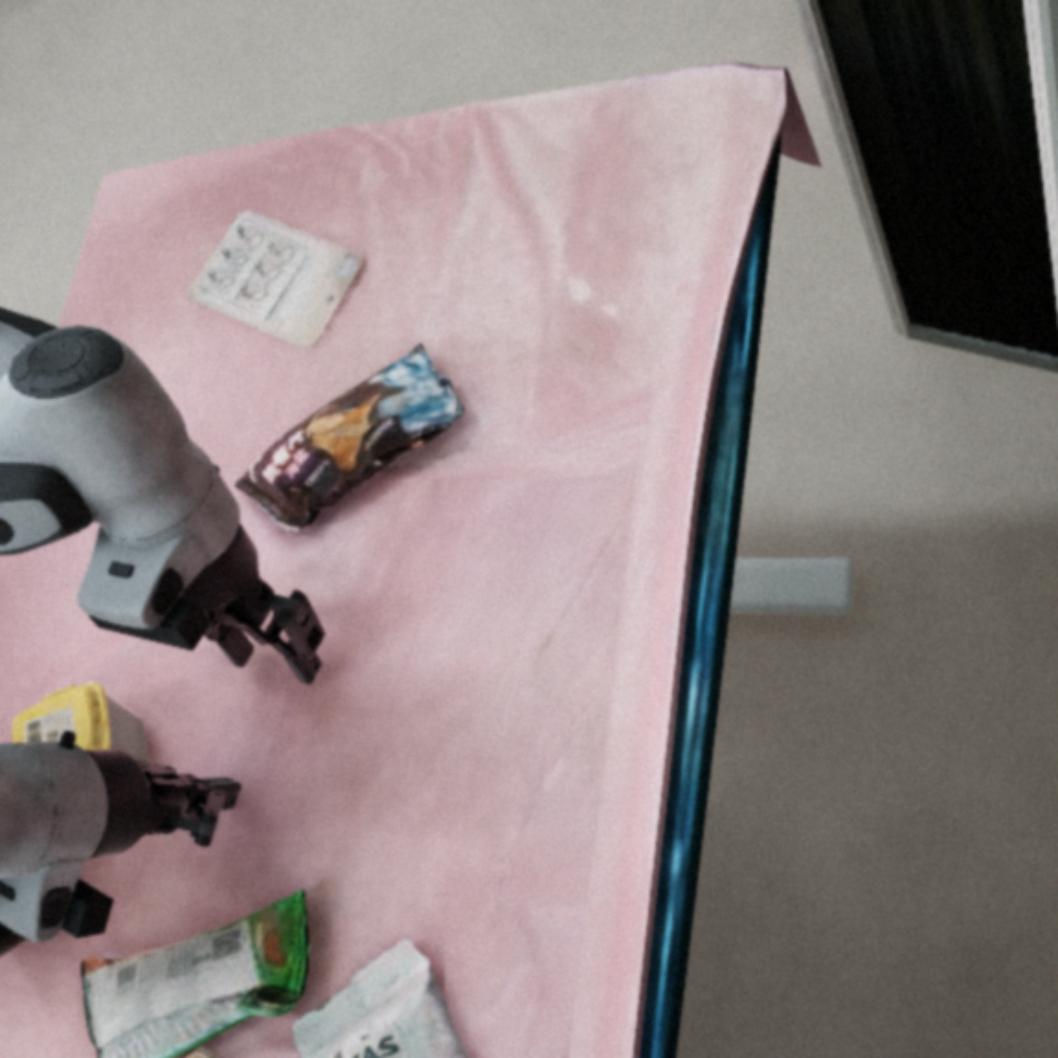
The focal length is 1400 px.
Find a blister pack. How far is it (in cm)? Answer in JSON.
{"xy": [269, 261], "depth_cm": 130.0}
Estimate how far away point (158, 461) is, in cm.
91.2
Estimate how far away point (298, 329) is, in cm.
127.0
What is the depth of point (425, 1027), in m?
0.967
